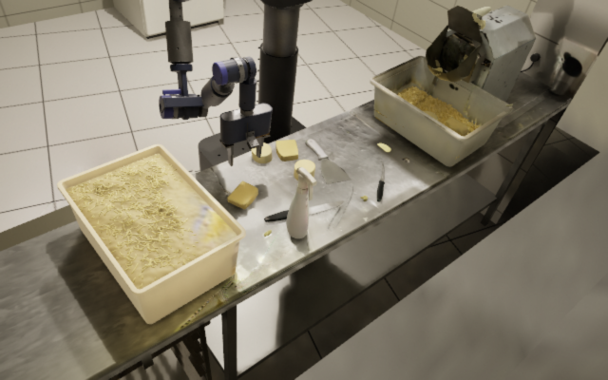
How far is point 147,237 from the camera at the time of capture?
111.6 centimetres

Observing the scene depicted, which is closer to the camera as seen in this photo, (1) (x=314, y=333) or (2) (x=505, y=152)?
(1) (x=314, y=333)

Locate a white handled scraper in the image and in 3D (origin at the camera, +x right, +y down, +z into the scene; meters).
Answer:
(332, 172), at (0.101, -0.061, 1.615)

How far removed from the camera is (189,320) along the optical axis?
3.790 ft

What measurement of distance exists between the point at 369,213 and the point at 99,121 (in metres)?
2.205

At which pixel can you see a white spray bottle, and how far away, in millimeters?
[294, 225], 1352 millimeters

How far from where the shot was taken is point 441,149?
166.7cm

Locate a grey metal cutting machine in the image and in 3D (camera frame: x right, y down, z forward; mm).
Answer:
(467, 56), at (600, -489, 1692)

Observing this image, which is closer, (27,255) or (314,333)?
(27,255)

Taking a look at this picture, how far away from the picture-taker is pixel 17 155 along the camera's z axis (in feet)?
8.846

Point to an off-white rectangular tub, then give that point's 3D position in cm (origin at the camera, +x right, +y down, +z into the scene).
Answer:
(423, 126), at (43.3, -22.9, 167.7)

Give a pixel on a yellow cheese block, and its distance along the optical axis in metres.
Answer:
[238,198], 1.456 metres

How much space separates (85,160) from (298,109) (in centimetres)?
143.2

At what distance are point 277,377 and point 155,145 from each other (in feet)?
3.692

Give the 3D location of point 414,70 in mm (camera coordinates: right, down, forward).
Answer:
(459, -494, 1915)

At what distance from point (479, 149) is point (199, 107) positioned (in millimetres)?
1063

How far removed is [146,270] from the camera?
3.445 ft

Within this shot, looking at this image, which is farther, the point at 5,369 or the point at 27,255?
the point at 27,255

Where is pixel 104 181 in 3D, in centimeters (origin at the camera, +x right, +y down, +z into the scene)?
(-52.8, -2.1, 122.6)

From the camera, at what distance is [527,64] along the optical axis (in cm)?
217.4

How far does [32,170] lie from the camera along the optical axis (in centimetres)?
262.2

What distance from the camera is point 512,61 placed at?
5.905 feet
